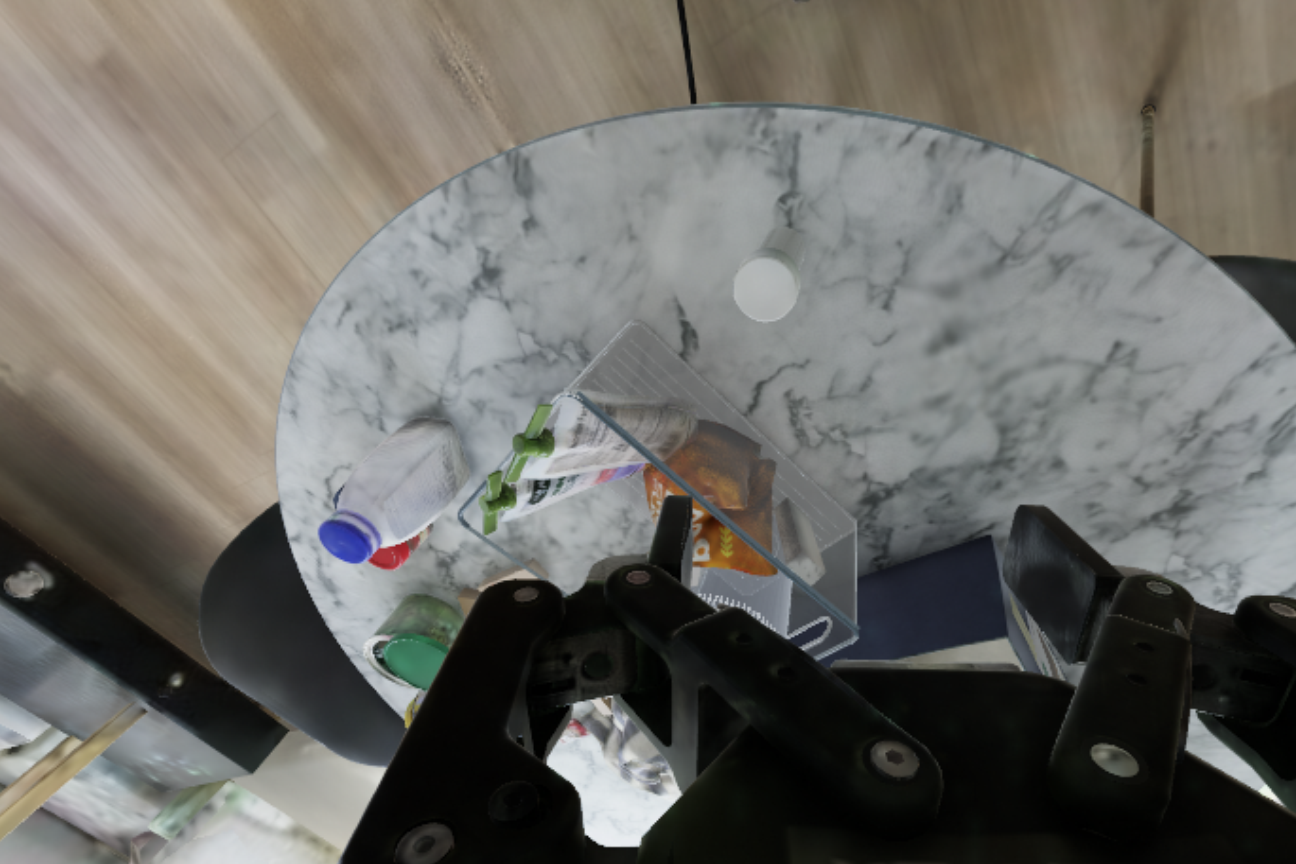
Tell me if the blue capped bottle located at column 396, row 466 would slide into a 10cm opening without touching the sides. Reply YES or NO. YES
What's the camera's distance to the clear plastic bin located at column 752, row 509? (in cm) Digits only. 42.8
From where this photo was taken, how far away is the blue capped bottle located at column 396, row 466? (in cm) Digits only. 48.6
